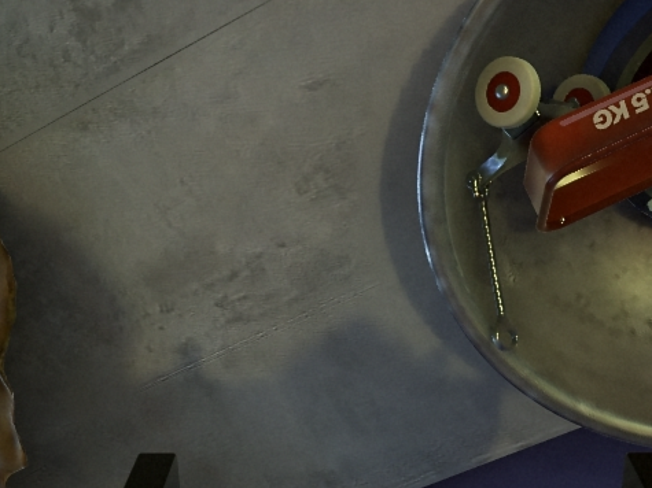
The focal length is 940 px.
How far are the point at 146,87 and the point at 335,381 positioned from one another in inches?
5.81

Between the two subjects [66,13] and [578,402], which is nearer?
[578,402]

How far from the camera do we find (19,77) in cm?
35.3

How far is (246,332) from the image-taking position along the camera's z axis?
0.397m

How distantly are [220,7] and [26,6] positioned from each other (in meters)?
0.070

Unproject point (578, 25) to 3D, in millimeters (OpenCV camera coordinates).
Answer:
(86, -75, 317)

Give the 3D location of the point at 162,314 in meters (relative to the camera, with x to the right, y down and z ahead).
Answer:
(-0.068, 0.030, 0.396)

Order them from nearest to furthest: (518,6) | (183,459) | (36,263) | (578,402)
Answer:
(518,6)
(578,402)
(36,263)
(183,459)

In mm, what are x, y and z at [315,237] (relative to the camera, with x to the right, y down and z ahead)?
(-4, -2, 373)

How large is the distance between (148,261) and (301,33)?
115 mm

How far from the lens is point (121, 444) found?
0.431 meters

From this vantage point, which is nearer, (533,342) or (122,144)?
(533,342)

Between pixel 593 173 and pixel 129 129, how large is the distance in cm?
17.2

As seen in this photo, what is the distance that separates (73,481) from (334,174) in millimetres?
202

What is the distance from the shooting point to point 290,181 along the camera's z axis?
36.3 cm

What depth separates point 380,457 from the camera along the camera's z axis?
1.382ft

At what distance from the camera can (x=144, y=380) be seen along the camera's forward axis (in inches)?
16.25

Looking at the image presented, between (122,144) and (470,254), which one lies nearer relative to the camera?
(470,254)

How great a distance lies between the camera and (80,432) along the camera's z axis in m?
0.429

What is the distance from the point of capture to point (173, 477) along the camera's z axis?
0.176 m

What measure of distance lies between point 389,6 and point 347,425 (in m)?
0.186

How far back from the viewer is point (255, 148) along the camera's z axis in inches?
14.09

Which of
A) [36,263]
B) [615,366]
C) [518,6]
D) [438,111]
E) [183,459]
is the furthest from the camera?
[183,459]
